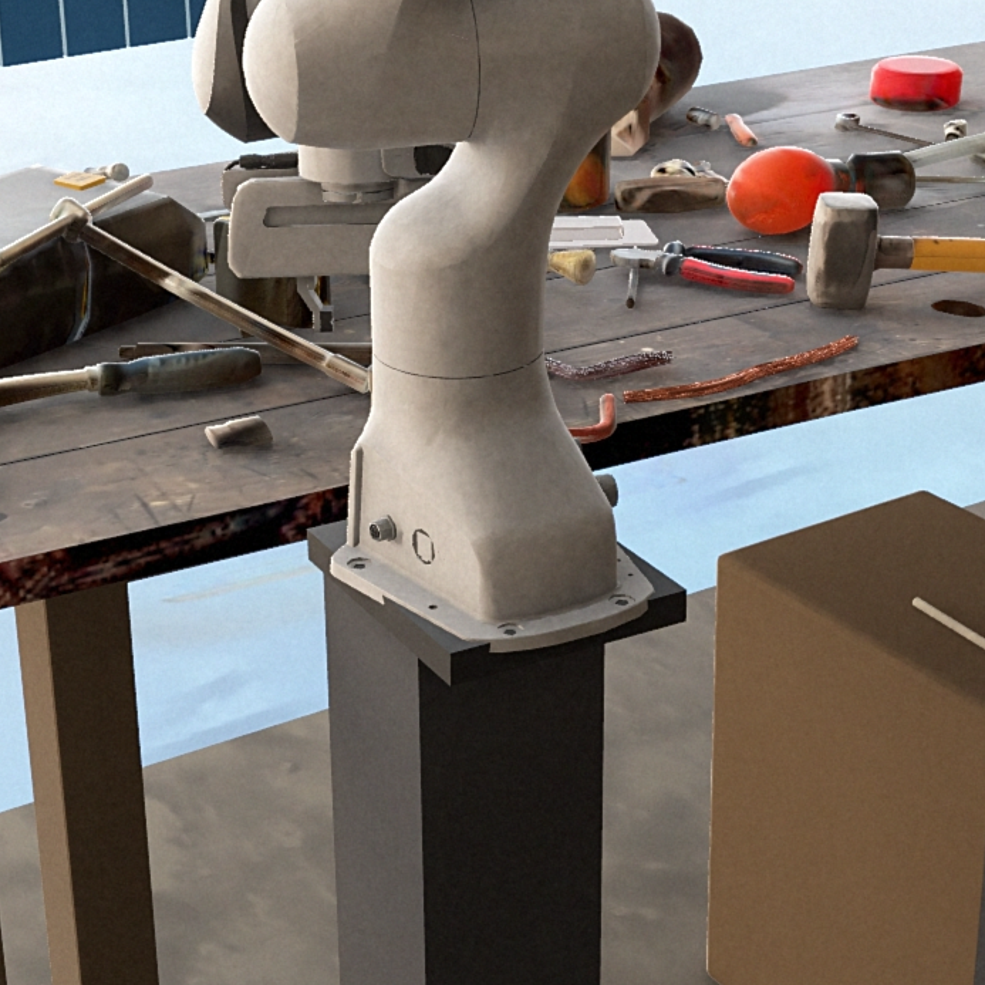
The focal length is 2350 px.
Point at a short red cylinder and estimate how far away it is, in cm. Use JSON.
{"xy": [910, 94], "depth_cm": 257.1}
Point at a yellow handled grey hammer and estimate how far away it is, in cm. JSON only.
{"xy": [852, 239], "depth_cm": 197.2}
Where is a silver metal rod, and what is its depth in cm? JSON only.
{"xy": [67, 225], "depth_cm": 192.4}
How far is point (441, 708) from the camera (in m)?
1.518
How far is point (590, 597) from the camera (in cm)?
146.2
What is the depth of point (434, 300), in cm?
144.0
